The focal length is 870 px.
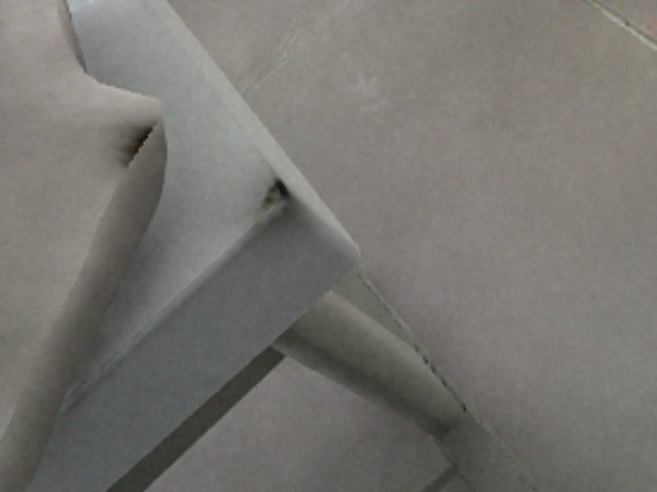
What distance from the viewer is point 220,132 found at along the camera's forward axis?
224mm

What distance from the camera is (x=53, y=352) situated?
0.186 meters

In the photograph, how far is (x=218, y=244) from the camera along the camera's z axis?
209 mm

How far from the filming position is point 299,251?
0.219 meters

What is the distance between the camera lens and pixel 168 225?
0.220 metres

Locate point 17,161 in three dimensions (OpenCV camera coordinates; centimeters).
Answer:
(-6.8, -1.9, 18.6)

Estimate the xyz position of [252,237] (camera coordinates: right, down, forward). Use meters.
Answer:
(-0.019, -0.002, 0.207)

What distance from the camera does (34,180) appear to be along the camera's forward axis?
0.184 metres

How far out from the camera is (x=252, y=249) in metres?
0.209

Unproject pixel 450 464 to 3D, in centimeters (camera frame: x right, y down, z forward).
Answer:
(12.0, 21.8, 89.6)

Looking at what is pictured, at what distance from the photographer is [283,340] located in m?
0.680

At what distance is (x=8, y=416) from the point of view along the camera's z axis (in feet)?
0.596
